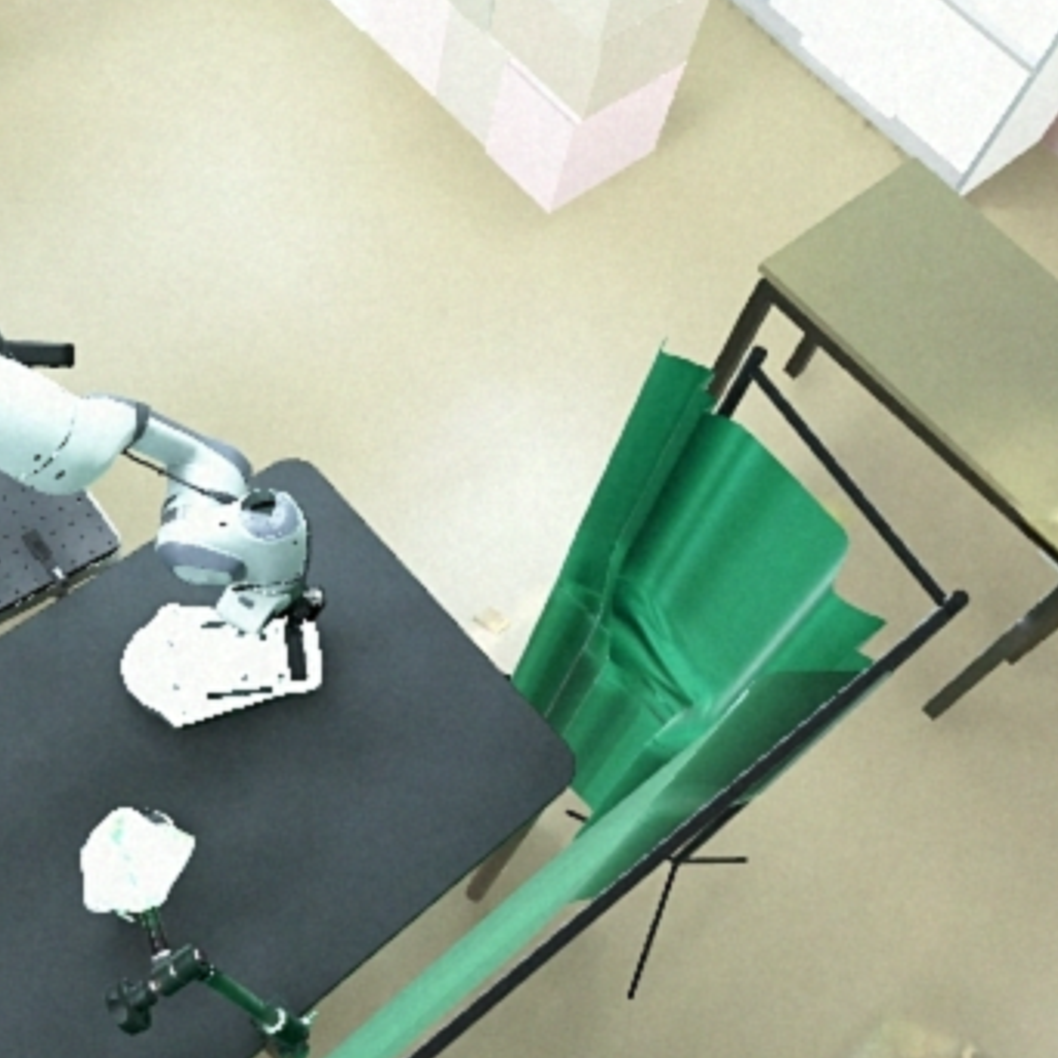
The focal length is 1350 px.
the white cloth at (150, 858) real width (metres): 0.12
